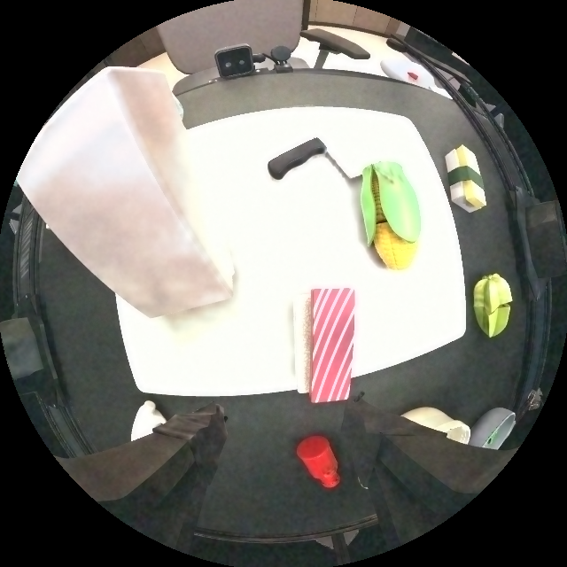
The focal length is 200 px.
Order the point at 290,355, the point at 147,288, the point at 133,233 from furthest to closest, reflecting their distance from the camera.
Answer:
the point at 290,355
the point at 147,288
the point at 133,233

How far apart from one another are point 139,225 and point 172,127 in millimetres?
52

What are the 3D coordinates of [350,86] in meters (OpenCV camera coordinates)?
(0.088, -0.261, 0.158)

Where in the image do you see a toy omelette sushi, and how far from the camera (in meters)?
(464, 167), 0.125 meters

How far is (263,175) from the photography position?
148 mm

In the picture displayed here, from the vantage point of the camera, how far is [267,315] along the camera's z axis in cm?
14.6

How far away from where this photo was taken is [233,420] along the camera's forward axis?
0.151 meters

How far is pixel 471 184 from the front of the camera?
0.396 ft

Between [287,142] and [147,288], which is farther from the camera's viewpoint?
[287,142]

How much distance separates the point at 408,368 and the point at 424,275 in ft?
0.297

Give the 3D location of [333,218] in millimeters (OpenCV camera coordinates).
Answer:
(40, -52, 148)

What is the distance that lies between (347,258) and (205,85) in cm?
29.6

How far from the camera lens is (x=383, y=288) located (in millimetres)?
147

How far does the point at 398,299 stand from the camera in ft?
0.483

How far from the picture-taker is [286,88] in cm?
15.7

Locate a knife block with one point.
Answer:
(153, 251)

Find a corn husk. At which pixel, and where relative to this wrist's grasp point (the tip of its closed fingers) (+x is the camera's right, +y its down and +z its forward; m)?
[407,218], offset (0.079, -0.094, 0.040)

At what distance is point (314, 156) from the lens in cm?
14.8

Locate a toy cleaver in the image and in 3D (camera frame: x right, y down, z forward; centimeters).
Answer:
[351,142], at (6.3, -13.0, 14.3)

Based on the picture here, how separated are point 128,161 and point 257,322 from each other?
0.424 feet

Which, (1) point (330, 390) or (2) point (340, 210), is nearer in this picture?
(1) point (330, 390)

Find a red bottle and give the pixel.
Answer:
[308,451]
